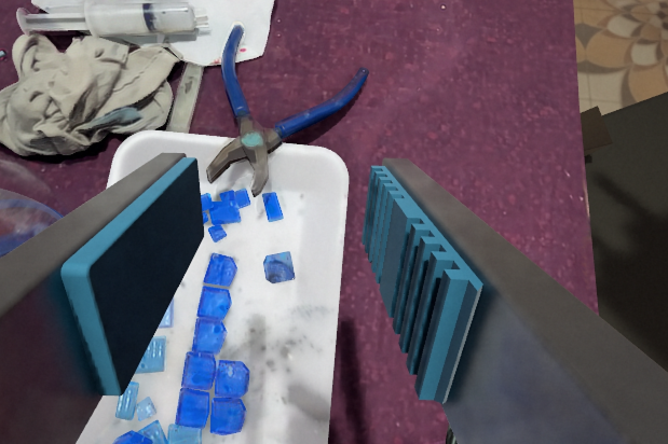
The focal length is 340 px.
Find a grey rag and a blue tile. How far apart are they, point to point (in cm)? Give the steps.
Grey rag: at (96, 77), depth ≈ 23.4 cm
Blue tile: at (203, 336), depth ≈ 21.4 cm
Difference in the image plane ≈ 19.1 cm
Depth difference = 23.4 - 21.4 = 2.0 cm
Total distance = √(difference in the image plane² + depth difference²) = √(19.1² + 2.0²) = 19.2 cm
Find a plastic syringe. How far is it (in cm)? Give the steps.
Position in the image: (128, 18)
Opposite edges: (16, 16), (195, 22)
Size in the image = √((195 - 16)² + (22 - 16)²) = 179 px
True size ≈ 13.1 cm
Depth = focal length × true size / size in the image = 340 × 13.1 / 179 = 24.9 cm
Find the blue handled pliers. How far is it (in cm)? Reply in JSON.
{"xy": [249, 132], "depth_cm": 21.9}
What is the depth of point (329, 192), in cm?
22.4
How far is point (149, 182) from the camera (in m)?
0.061
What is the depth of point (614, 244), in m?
0.561
